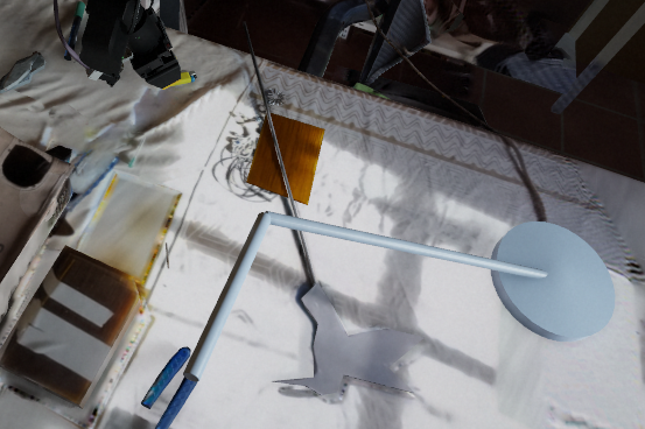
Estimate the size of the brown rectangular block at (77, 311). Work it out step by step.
Real span ≈ 17.3 cm
Edges: (37, 385), (105, 263)
Span in pixels = sqrt((105 - 37)^2 + (385 - 263)^2) = 140 px
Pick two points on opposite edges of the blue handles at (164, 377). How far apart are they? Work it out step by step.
Real span ≈ 9.5 cm
Edges: (143, 405), (188, 347)
Span in pixels = sqrt((188 - 143)^2 + (405 - 347)^2) = 73 px
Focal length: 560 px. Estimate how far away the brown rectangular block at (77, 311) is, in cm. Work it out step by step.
Distance from the camera = focal length * real span / span in pixels = 560 * 17.3 / 140 = 69.2 cm
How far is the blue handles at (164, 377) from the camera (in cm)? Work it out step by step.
Distance from the camera = focal length * real span / span in pixels = 560 * 9.5 / 73 = 72.9 cm
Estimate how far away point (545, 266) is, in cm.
88.8
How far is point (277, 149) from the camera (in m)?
0.946
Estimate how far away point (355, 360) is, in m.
0.780
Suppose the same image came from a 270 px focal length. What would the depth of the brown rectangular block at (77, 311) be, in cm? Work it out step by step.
Distance from the camera = focal length * real span / span in pixels = 270 * 17.3 / 140 = 33.4 cm
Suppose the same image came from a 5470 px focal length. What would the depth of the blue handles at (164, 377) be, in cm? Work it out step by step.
Distance from the camera = focal length * real span / span in pixels = 5470 * 9.5 / 73 = 711.8 cm
